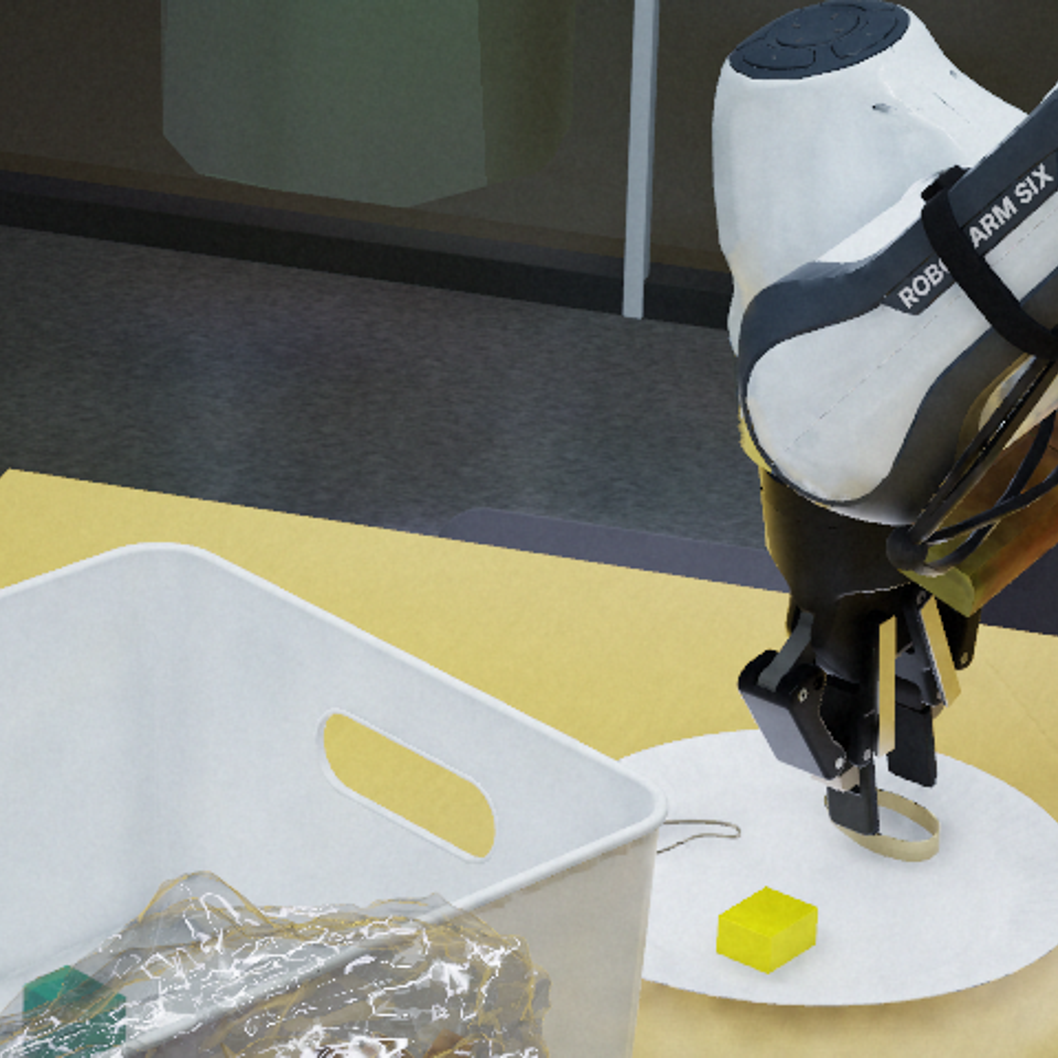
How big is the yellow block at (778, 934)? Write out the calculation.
Real size ≈ 3.8 cm
Endpoints: (722, 912), (810, 947)
Apparent size = √((810 - 722)² + (947 - 912)²) = 95 px
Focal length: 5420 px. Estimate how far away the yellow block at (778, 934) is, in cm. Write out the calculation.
Distance from the camera = focal length × real size / apparent size = 5420 × 3.8 / 95 = 216.8 cm
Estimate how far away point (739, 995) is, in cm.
206.1
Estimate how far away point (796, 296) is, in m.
1.914
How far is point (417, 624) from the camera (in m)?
2.380
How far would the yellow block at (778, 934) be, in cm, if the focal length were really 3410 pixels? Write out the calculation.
Distance from the camera = focal length × real size / apparent size = 3410 × 3.8 / 95 = 136.4 cm
